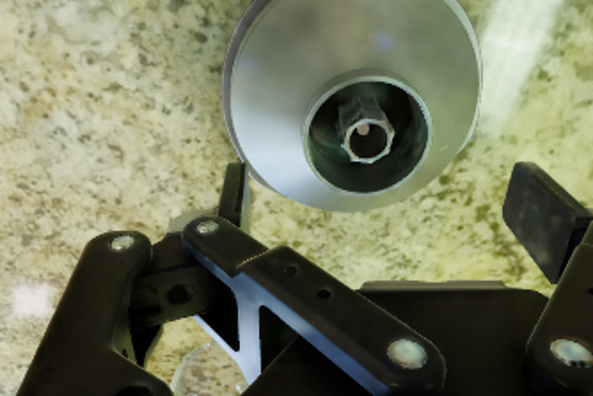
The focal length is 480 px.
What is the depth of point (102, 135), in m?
0.29
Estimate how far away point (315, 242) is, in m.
0.33
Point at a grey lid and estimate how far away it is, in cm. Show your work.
Pixel: (371, 128)
Edge pixels: (221, 66), (480, 98)
Size in pixels = √((480 − 221)² + (98 − 66)²) = 261 px
Real size ≈ 13.0 cm
Depth = focal length × real size ÷ size in pixels = 480 × 13.0 ÷ 261 = 23.9 cm
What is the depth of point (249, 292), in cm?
9.2
